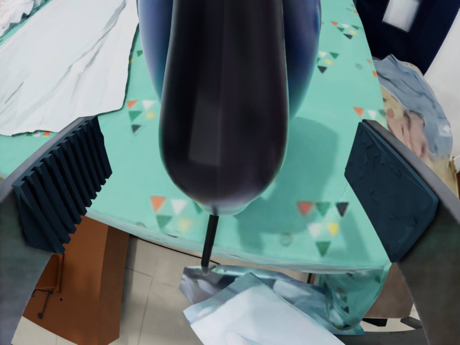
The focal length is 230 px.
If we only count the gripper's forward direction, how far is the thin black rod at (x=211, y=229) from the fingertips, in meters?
0.08 meters
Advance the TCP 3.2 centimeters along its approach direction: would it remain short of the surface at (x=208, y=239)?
Yes
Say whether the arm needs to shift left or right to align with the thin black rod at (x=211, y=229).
Left
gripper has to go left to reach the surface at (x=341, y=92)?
No
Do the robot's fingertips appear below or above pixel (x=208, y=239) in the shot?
Above
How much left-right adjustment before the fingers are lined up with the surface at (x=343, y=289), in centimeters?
18 centimeters to the right
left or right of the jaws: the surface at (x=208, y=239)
Left
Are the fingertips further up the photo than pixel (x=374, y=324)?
Yes
